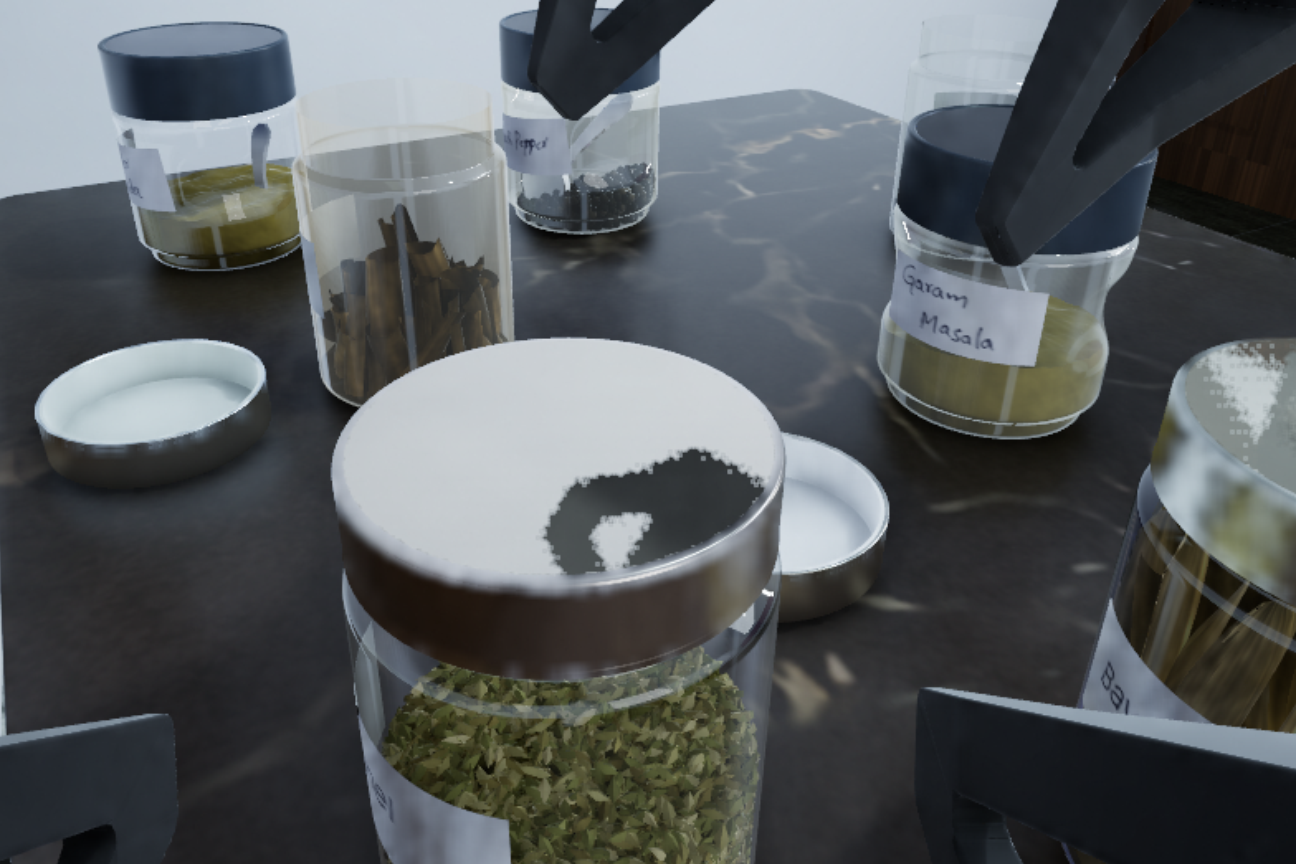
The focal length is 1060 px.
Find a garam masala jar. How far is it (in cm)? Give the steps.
Pixel: (1032, 362)
Edge pixels: (883, 313), (1107, 342)
Apparent size = √((1107 - 883)² + (342 - 313)²) = 226 px
Physical size ≈ 8.2 cm
Distance = focal length × physical size / apparent size = 1060 × 8.2 / 226 = 38.5 cm
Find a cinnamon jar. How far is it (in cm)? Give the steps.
Pixel: (372, 177)
Edge pixels: (302, 251), (509, 223)
Apparent size = √((509 - 302)² + (251 - 223)²) = 209 px
Physical size ≈ 7.7 cm
Distance = focal length × physical size / apparent size = 1060 × 7.7 / 209 = 39.1 cm
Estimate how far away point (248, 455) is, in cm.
38.1
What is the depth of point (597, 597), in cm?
15.0
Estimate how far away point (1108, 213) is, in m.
0.353
